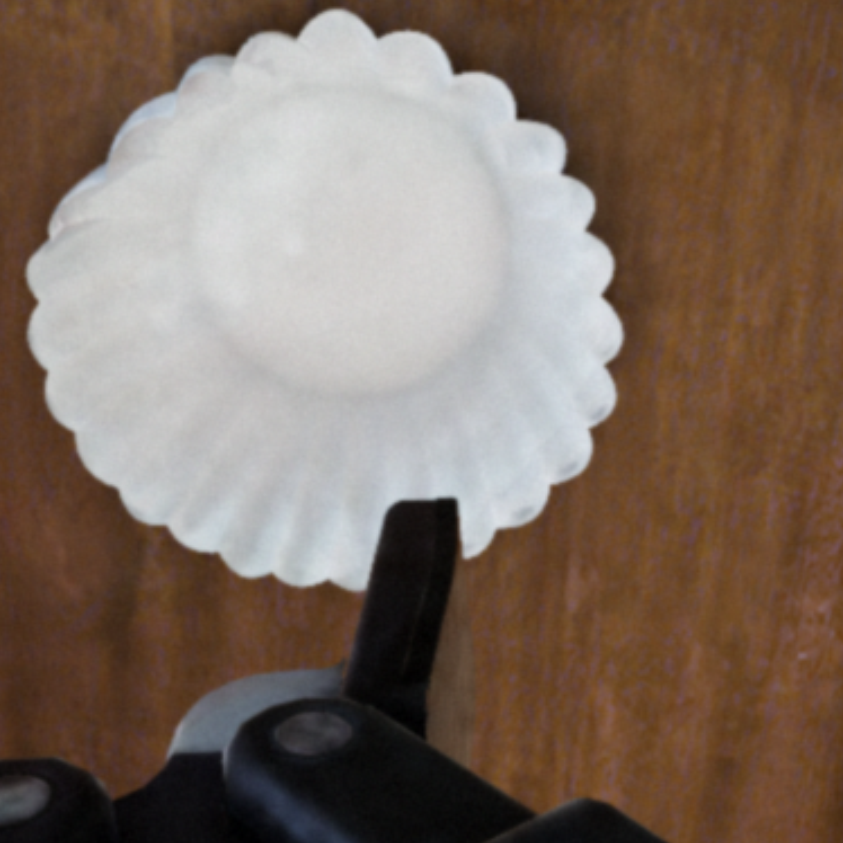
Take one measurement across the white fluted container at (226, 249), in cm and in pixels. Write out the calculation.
Physical size ≈ 14.8 cm
Edges: (134, 112), (537, 516)
Size in the image = sqrt((537 - 134)^2 + (516 - 112)^2) = 571 px
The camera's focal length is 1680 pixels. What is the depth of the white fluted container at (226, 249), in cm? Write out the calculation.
Depth = focal length * physical size / size in the image = 1680 * 14.8 / 571 = 43.5 cm
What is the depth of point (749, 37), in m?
0.456
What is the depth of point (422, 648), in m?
0.124
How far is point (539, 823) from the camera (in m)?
0.093
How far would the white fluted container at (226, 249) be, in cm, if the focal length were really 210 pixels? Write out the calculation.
Depth = focal length * physical size / size in the image = 210 * 14.8 / 571 = 5.4 cm
